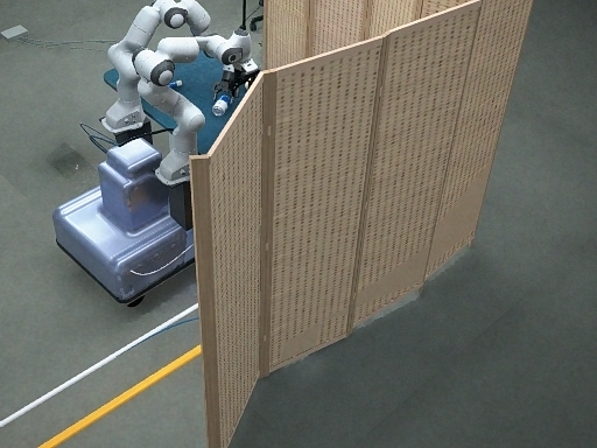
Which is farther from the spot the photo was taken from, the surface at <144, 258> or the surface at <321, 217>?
Farther: the surface at <144, 258>

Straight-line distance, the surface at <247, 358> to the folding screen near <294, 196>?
Roughly 0.83m.

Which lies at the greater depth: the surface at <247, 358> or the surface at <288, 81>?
The surface at <247, 358> is the more distant one.

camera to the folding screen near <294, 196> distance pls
I'd say 3.41m.

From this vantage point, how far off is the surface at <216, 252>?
That's 2.90m.

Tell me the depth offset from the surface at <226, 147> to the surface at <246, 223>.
Estimated 0.47m.

